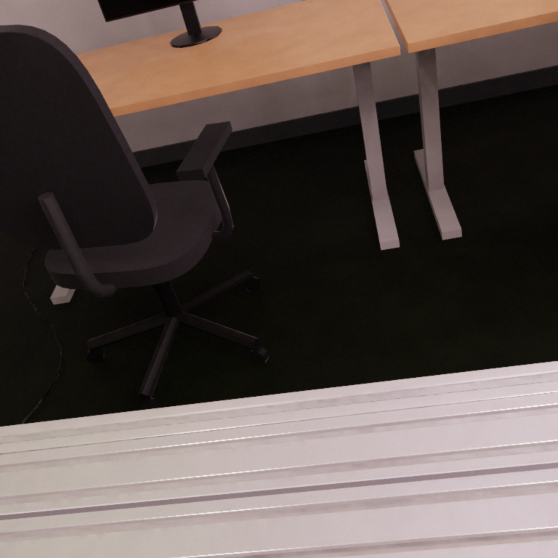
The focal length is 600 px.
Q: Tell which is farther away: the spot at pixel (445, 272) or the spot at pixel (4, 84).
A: spot at pixel (445, 272)
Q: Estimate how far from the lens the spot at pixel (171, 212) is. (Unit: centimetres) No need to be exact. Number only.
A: 174
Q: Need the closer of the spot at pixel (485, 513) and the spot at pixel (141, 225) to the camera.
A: spot at pixel (485, 513)
